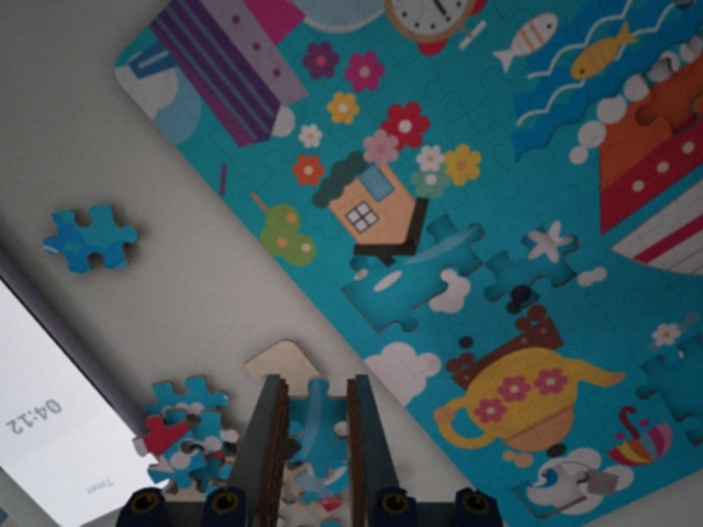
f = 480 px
<question>Estimate the distance that separates the spot at pixel (242, 86) and the spot at pixel (583, 248). Measure in centimetres. Answer in a sentence.</question>
<answer>The 3D distance between the spot at pixel (242, 86) and the spot at pixel (583, 248) comes to 14.9 centimeters.</answer>
<question>how far apart the spot at pixel (99, 43) and the spot at pixel (177, 346)
Measure in centimetres. Answer in a sentence.</question>
<answer>Measured point to point, the spot at pixel (99, 43) and the spot at pixel (177, 346) are 13.2 centimeters apart.</answer>
<question>how far between the spot at pixel (113, 225) and the spot at pixel (42, 408)
Measure in centimetres. Answer in a sentence.</question>
<answer>The distance separating the spot at pixel (113, 225) and the spot at pixel (42, 408) is roughly 10.2 centimeters.</answer>
<question>What's the range from the camera to the spot at pixel (42, 408), in centimetres? Answer in a sentence.</question>
<answer>In this image, the depth of the spot at pixel (42, 408) is roughly 22.6 centimeters.</answer>
<question>does the spot at pixel (113, 225) exceed 35 centimeters in distance from the camera
Return a boolean.</question>
<answer>False</answer>
